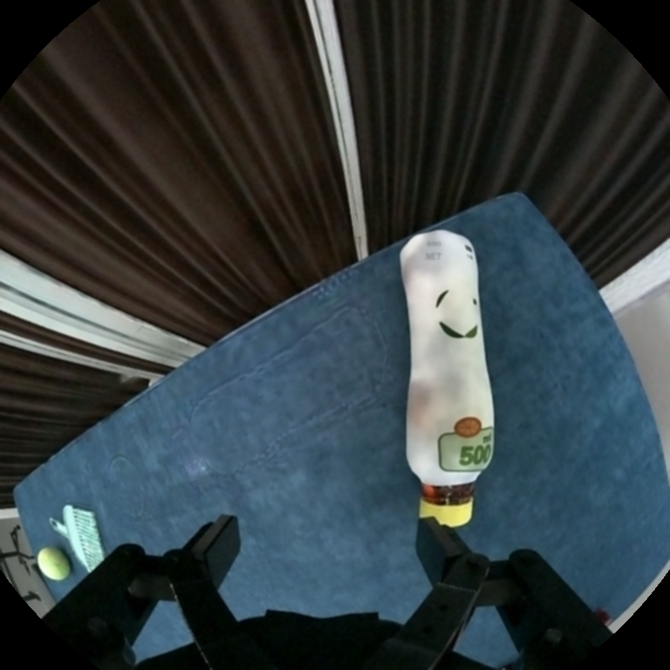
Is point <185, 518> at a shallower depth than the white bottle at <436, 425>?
no
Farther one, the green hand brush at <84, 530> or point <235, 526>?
the green hand brush at <84, 530>
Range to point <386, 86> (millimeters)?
264 millimeters
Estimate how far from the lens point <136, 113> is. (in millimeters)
168 millimeters
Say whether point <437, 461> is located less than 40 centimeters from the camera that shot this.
yes
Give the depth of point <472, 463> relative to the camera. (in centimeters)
15.0 centimeters
